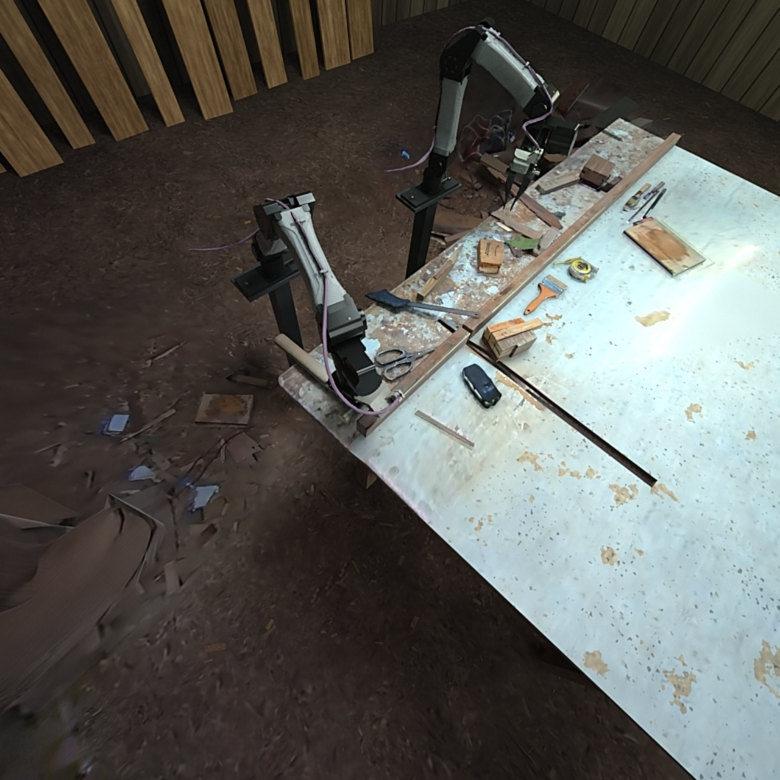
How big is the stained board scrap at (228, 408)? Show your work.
Physical span ≈ 21.7 cm
Endpoints: (199, 407), (251, 410)
Span in pixels = √((251 − 199)² + (410 − 407)²) = 52 px
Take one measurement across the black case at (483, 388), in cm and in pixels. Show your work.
Physical span ≈ 12.1 cm
Endpoints: (467, 366), (495, 405)
Span in pixels = √((495 − 467)² + (405 − 366)²) = 48 px
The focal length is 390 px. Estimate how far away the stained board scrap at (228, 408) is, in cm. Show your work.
Distance from the camera = focal length × physical span / span in pixels = 390 × 21.7 / 52 = 162.8 cm
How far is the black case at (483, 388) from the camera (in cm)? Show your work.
Distance from the camera = focal length × physical span / span in pixels = 390 × 12.1 / 48 = 98.3 cm
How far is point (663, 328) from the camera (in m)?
1.143
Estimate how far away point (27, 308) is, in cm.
190.7
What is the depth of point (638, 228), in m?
1.326
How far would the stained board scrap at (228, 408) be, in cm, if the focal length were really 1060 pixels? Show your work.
Distance from the camera = focal length × physical span / span in pixels = 1060 × 21.7 / 52 = 442.3 cm
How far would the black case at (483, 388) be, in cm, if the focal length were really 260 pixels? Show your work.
Distance from the camera = focal length × physical span / span in pixels = 260 × 12.1 / 48 = 65.5 cm
